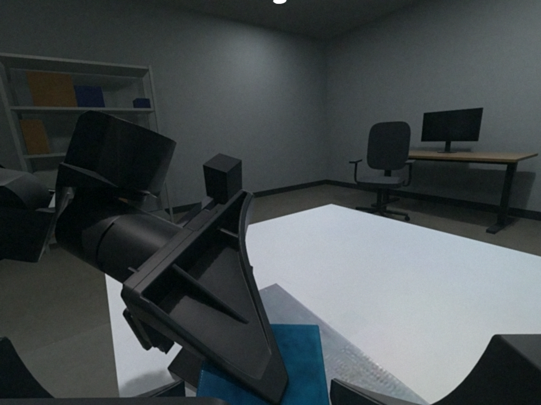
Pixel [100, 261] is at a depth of 189 mm.
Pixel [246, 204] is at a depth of 177 mm.
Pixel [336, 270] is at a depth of 527 mm.
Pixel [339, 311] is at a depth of 408 mm.
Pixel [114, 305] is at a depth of 448 mm.
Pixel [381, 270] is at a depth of 522 mm.
